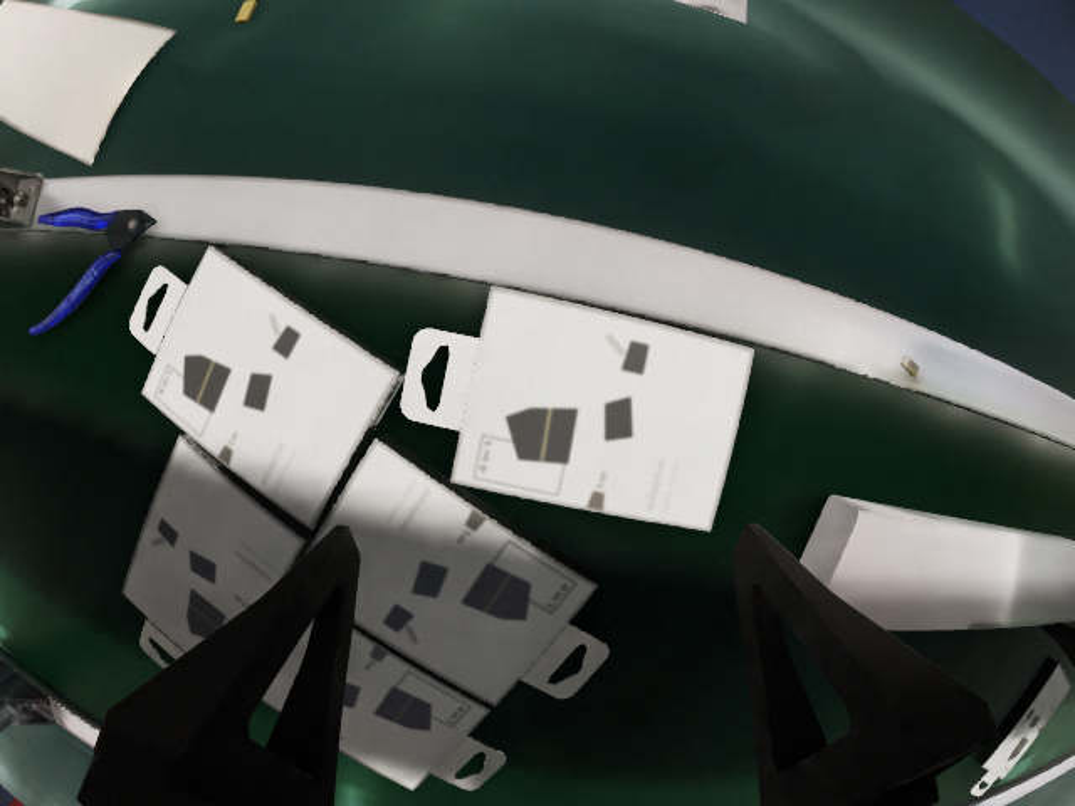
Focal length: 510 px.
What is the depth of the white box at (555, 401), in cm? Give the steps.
True size ≈ 16.2 cm
Edge pixels: (406, 369), (733, 441)
Apparent size = √((733 - 406)² + (441 - 369)²) = 335 px
Distance = focal length × true size / apparent size = 510 × 16.2 / 335 = 24.7 cm
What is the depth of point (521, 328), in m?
0.232
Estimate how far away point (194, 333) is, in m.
0.227
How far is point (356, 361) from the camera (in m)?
0.231
